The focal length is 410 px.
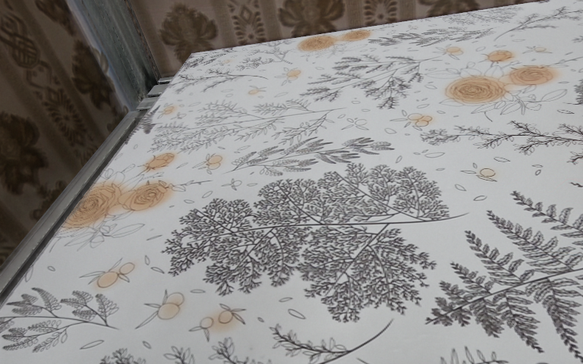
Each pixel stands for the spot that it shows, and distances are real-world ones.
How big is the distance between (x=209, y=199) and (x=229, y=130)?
8.0 centimetres

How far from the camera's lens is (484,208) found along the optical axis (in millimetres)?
206

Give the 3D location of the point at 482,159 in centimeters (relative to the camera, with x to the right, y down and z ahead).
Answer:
(11.0, -1.3, 23.4)

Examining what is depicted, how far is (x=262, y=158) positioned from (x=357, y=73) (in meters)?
0.128

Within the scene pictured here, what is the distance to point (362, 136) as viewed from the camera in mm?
275

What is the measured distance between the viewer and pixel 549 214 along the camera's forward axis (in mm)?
195

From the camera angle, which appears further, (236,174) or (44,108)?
(44,108)

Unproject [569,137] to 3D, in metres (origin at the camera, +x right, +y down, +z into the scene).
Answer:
(0.160, -0.026, 0.234)

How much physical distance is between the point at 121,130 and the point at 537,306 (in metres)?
0.366

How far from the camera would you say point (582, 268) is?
0.171 m

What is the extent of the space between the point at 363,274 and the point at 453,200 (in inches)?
2.62

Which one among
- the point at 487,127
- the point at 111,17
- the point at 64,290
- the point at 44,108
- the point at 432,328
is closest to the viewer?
the point at 432,328

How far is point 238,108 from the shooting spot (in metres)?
0.341

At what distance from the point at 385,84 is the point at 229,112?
0.422 feet

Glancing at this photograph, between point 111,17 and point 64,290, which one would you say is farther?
point 111,17

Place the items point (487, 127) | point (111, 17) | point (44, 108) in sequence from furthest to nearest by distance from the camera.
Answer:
point (111, 17), point (44, 108), point (487, 127)

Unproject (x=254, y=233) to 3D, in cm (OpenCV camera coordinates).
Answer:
(-2.0, 2.9, 22.5)

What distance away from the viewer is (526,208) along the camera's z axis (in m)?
0.201

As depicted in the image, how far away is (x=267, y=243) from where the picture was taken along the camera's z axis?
21.7cm

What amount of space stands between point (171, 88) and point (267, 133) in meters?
0.154

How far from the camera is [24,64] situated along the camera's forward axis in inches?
14.01

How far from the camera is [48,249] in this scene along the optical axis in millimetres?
250

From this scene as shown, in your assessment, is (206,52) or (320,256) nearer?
(320,256)
